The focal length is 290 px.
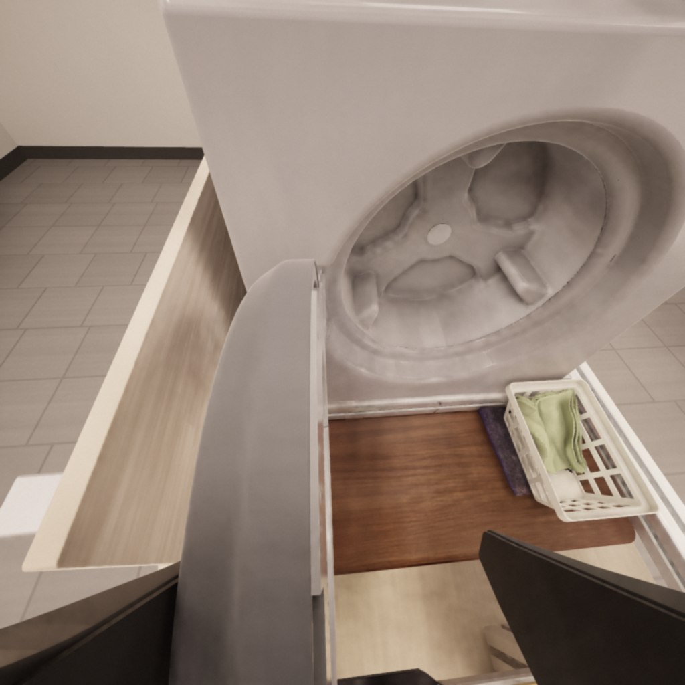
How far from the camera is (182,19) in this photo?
10.3 cm

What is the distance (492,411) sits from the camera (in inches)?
15.64

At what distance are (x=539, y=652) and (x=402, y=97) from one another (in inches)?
7.42

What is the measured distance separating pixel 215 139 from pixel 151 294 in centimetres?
8.0

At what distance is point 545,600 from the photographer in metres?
0.07

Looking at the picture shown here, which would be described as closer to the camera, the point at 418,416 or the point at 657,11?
the point at 657,11

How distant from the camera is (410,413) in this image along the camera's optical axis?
1.322 feet

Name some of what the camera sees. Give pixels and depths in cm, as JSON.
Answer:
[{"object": "purple cloth", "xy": [508, 464], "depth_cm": 36.0}, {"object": "white basket", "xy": [565, 482], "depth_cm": 35.2}, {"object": "washing machine door", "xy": [271, 601], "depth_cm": 4.3}]

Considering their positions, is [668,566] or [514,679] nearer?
[514,679]

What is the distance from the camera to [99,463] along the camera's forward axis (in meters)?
0.10

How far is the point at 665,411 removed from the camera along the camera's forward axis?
1.35 meters

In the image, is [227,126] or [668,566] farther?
[668,566]

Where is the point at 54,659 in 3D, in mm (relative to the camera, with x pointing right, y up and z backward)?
(-32, -35, -32)

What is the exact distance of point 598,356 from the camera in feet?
5.01

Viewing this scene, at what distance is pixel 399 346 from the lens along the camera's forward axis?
0.35m

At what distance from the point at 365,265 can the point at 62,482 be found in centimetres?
29.4

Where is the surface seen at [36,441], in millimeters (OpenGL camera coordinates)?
(-1225, -395, -1170)

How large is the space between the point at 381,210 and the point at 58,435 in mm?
1573
